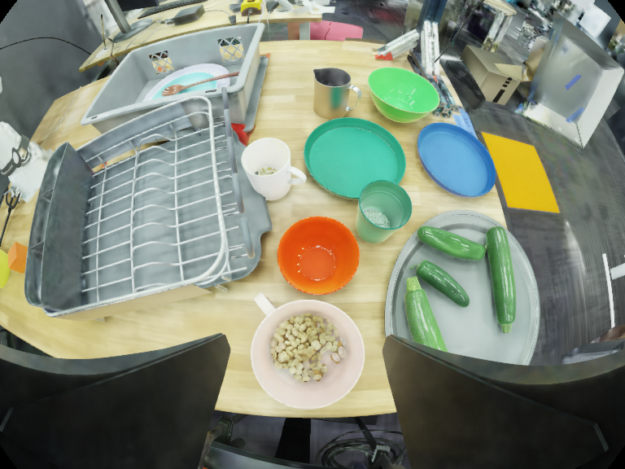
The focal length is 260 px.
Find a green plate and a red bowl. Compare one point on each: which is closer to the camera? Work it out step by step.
Green plate: at (341, 169), depth ≈ 44.8 cm
Red bowl: at (308, 241), depth ≈ 39.3 cm
Compare the depths: 39.3 < 44.8
Answer: red bowl
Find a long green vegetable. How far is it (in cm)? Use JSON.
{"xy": [414, 304], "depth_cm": 33.2}
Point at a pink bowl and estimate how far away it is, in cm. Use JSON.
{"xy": [291, 392], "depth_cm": 28.3}
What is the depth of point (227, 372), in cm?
33.1
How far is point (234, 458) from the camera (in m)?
0.251
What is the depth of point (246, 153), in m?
0.372
